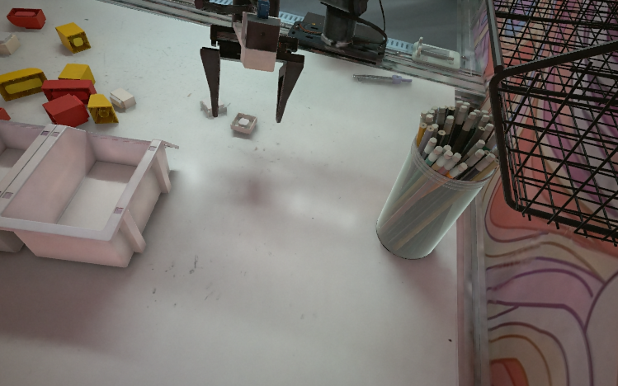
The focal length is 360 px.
Which is further off, the black wire basket at (617, 47) or the yellow curved toy brick at (7, 87)?
Answer:
The yellow curved toy brick
How much distance separates the camera from the spot at pixel (179, 385), in millimetres?
Answer:
340 mm
Would you say the spot at pixel (167, 176) sits under 1100 mm away from the camera?
Answer:
Yes
camera to the spot at pixel (30, 34) longer than camera to the spot at pixel (430, 294)?
Answer:
Yes
Say how far the spot at pixel (230, 255) is from the black wire basket at (617, 47). In millimetres, please.
Answer:
389 mm
